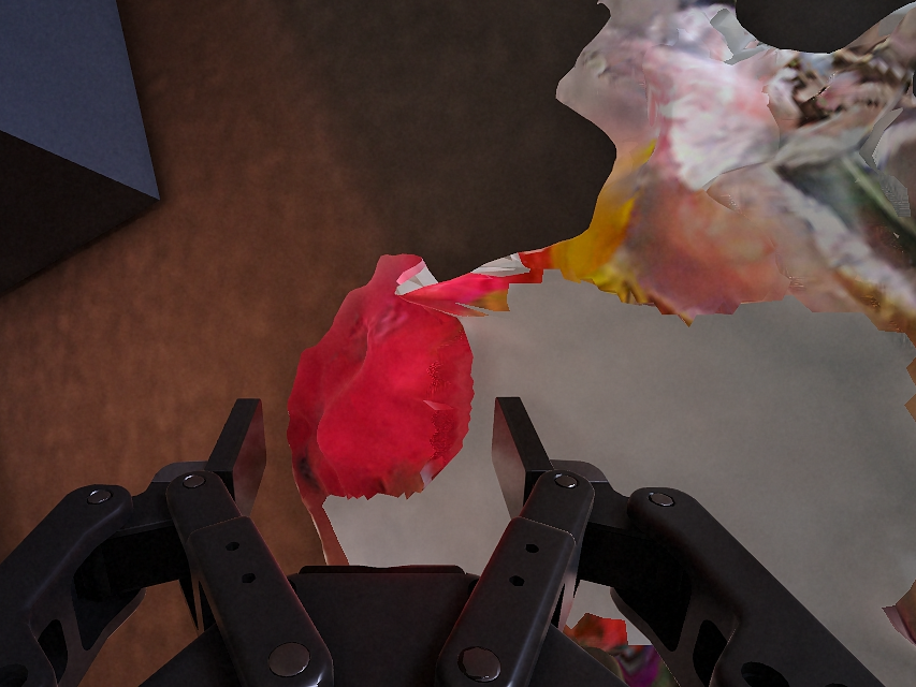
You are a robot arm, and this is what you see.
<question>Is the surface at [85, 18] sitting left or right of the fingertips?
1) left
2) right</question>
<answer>1</answer>
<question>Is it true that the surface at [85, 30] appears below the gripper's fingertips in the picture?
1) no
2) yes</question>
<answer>1</answer>
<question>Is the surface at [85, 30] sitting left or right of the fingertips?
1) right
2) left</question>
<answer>2</answer>
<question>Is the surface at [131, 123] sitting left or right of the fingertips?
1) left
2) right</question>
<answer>1</answer>
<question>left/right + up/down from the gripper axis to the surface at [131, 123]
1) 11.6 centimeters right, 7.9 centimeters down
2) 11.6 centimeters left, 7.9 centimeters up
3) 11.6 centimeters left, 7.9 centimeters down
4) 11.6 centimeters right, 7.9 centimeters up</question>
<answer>2</answer>
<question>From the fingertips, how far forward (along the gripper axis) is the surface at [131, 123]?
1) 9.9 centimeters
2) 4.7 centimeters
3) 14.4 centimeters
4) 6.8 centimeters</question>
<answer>3</answer>
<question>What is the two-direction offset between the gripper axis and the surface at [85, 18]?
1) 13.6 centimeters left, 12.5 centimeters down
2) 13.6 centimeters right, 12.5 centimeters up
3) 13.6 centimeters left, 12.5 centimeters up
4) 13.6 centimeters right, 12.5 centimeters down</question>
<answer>3</answer>
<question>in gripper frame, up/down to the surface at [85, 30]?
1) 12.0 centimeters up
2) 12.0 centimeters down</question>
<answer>1</answer>
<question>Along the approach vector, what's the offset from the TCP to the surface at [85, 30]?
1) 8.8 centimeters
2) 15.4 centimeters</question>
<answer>2</answer>
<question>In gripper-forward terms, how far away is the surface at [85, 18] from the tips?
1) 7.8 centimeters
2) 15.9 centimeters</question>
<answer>2</answer>
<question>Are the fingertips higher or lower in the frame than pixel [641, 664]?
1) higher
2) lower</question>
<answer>1</answer>
